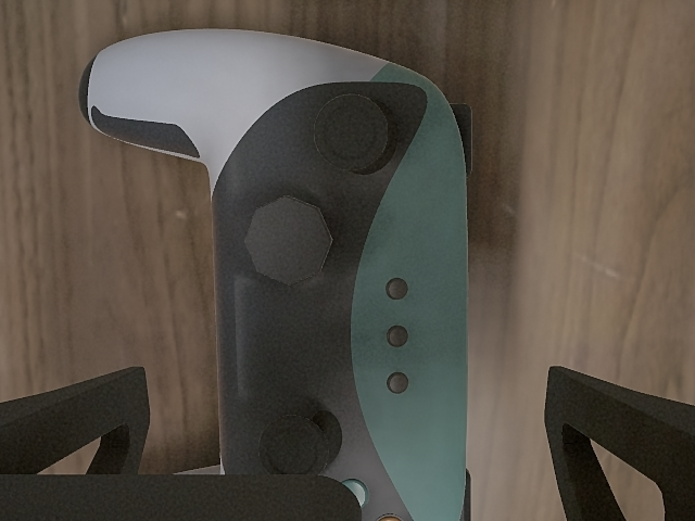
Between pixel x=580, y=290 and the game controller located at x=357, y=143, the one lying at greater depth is pixel x=580, y=290.
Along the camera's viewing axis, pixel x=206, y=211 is 234 mm out.
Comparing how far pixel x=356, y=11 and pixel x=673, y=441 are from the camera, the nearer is pixel x=673, y=441.
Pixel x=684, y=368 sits 238 mm from the camera.
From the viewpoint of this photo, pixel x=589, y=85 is 229 mm away.
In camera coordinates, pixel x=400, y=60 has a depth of 229 mm.
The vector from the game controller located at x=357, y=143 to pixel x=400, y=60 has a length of 65 mm.
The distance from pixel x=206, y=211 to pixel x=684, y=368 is 157 mm.
